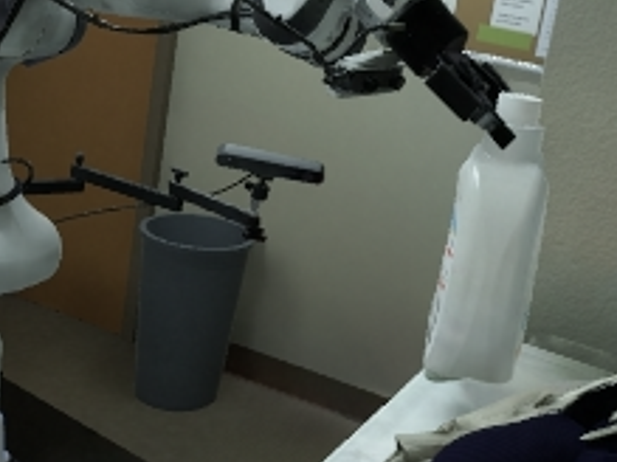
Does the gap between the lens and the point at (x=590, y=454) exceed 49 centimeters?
yes

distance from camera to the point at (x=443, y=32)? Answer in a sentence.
Relative to the camera, the point at (x=443, y=32) sits at a depth of 87.4 centimeters.

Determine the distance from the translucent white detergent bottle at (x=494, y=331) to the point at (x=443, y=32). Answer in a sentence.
The direct distance between the translucent white detergent bottle at (x=494, y=331) and the point at (x=443, y=32) works out to 31.1 centimeters.

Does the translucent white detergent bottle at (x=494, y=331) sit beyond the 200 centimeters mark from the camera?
no

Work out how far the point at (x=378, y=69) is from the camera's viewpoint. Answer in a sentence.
From the lens, the point at (x=378, y=69) is about 94.0 centimeters away.

